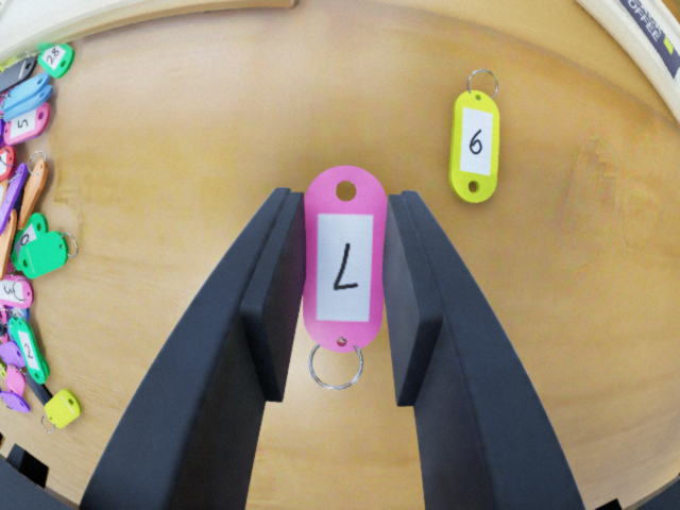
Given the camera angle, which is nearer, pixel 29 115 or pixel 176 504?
pixel 176 504

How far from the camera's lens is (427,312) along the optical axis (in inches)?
1.47

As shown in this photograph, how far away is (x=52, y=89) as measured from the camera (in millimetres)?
113

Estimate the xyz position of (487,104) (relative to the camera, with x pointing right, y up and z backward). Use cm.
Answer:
(6.3, 6.4, -11.4)

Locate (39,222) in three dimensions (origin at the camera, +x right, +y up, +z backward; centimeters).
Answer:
(-17.6, 1.9, -12.3)

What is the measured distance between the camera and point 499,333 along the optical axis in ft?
0.11

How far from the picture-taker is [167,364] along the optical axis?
0.03 meters

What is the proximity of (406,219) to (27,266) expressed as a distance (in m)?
0.22

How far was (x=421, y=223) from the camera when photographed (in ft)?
0.18

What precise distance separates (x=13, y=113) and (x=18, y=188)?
50 millimetres

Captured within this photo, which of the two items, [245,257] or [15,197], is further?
[15,197]

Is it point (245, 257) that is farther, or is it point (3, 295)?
point (3, 295)

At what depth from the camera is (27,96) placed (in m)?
0.10

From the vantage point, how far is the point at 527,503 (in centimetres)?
1.6

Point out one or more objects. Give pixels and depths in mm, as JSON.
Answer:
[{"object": "purple key tag", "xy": [16, 187], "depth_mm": 113}, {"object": "yellow key tag", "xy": [475, 151], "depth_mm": 117}, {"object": "pink key tag", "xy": [342, 233], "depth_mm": 79}]

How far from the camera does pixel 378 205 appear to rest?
77mm

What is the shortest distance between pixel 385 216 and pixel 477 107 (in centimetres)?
7.9

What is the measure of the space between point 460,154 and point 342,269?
0.08 m
